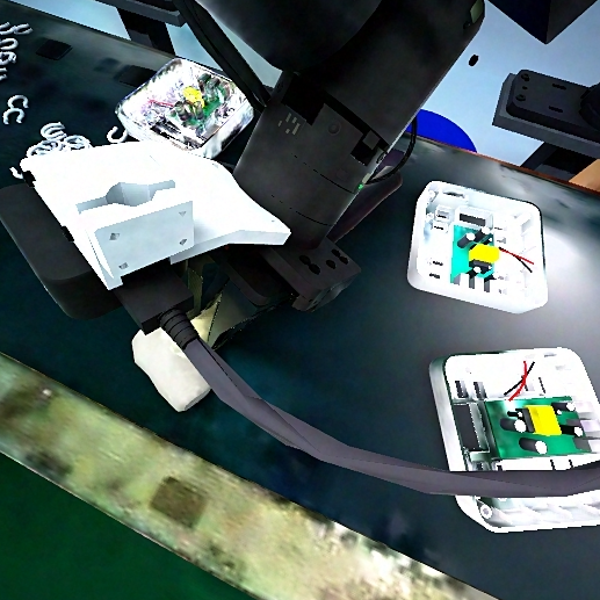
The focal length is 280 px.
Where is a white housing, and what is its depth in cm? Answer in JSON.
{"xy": [548, 427], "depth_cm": 17.3}
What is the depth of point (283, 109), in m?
0.107
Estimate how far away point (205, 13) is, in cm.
10.4
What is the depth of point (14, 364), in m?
0.198
